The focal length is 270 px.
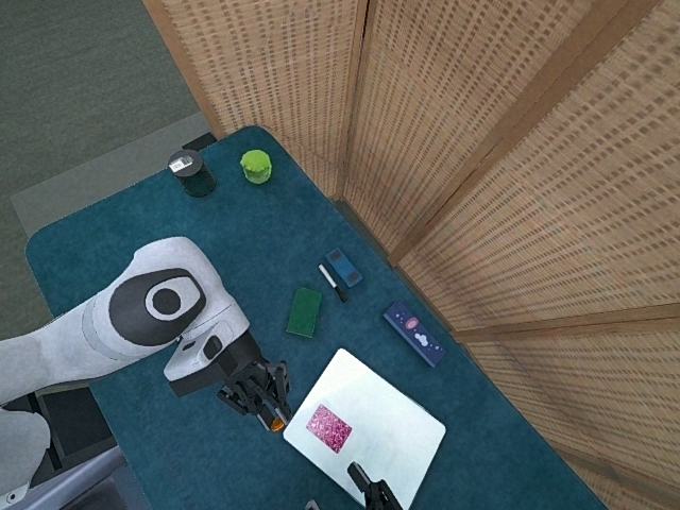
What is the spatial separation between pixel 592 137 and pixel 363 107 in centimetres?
67.8

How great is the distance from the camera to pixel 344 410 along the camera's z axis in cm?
59.4

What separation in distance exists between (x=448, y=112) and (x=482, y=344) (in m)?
0.993

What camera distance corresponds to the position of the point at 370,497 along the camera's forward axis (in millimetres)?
412

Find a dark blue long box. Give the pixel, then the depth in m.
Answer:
(419, 338), 0.626 m

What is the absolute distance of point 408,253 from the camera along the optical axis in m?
1.273

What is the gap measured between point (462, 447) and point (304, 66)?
41.76 inches

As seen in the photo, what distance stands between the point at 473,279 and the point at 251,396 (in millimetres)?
858

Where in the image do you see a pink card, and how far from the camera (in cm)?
(332, 426), 58.0 cm

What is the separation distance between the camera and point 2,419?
0.508 meters

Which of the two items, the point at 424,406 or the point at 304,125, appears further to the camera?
the point at 304,125

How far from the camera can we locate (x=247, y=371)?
0.421 m

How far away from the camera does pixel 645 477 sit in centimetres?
76.8

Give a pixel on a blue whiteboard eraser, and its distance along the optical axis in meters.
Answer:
(337,259), 0.690 meters

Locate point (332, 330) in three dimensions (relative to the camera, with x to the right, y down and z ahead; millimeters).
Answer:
(-20, 187, 654)

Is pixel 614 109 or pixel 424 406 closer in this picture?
pixel 614 109

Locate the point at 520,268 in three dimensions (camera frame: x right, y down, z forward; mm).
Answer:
(529, 39, 781)

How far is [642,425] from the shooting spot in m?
0.707

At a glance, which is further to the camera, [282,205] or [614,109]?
[282,205]

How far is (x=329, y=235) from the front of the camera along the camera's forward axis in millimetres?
736
